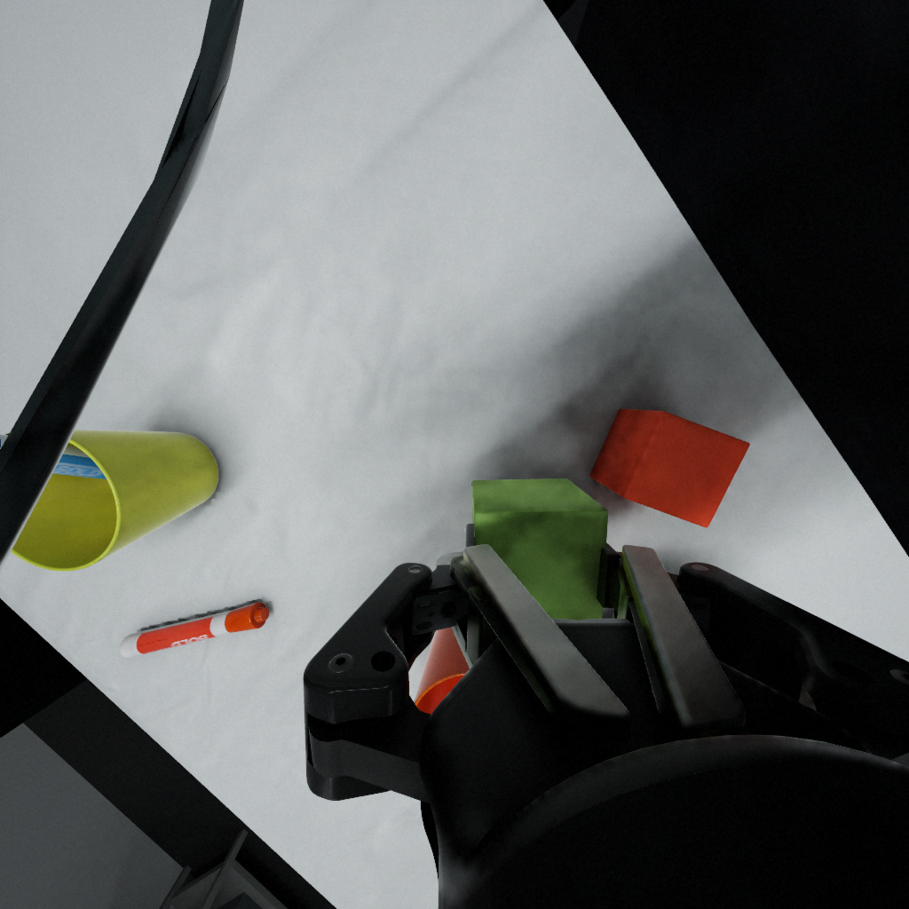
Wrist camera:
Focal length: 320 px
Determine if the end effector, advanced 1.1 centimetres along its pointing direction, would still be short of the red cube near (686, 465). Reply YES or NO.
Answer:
YES
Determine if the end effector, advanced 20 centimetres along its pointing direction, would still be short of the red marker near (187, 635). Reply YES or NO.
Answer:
NO
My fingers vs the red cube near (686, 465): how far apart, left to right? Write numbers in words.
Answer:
Right nine centimetres
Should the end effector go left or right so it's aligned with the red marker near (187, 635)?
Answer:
Left
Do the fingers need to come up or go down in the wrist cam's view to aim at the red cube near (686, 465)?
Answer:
Up
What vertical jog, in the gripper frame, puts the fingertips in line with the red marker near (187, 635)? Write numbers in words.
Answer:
Down eleven centimetres
